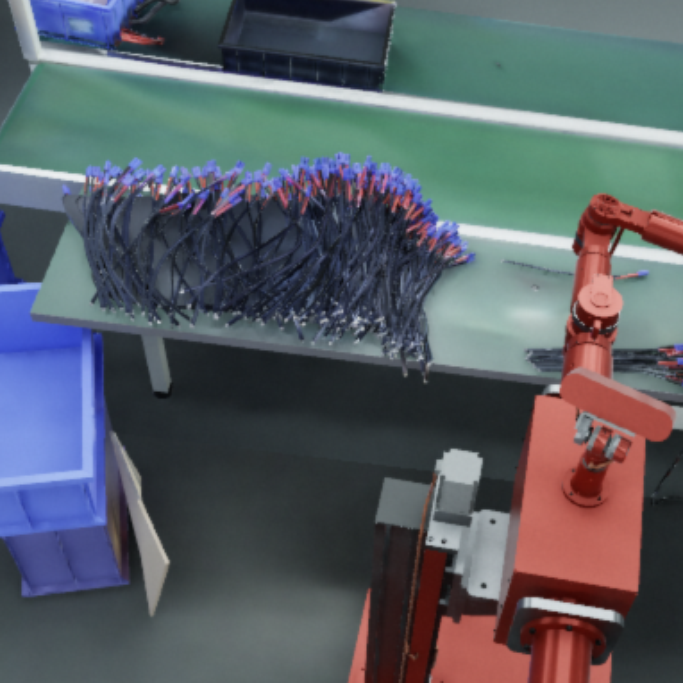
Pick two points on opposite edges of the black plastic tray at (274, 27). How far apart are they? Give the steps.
Physical size ≈ 40.7 cm
Opposite edges: (223, 26), (389, 47)
Size in the image = √((389 − 223)² + (47 − 26)²) = 167 px
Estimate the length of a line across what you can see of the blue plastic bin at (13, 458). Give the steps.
Physical size ≈ 54.3 cm
Opposite edges: (15, 284), (15, 534)
Size in the image = 534 − 284 = 250 px
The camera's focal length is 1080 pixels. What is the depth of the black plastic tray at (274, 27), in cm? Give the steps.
Depth = focal length × physical size ÷ size in the image = 1080 × 40.7 ÷ 167 = 263.2 cm
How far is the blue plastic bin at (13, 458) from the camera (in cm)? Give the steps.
Depth = focal length × physical size ÷ size in the image = 1080 × 54.3 ÷ 250 = 234.6 cm
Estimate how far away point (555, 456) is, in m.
1.543
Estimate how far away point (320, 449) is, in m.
2.965
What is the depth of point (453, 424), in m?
3.062
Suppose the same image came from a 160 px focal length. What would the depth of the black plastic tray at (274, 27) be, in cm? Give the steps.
Depth = focal length × physical size ÷ size in the image = 160 × 40.7 ÷ 167 = 39.0 cm
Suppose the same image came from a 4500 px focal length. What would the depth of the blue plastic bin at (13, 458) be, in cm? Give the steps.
Depth = focal length × physical size ÷ size in the image = 4500 × 54.3 ÷ 250 = 977.4 cm
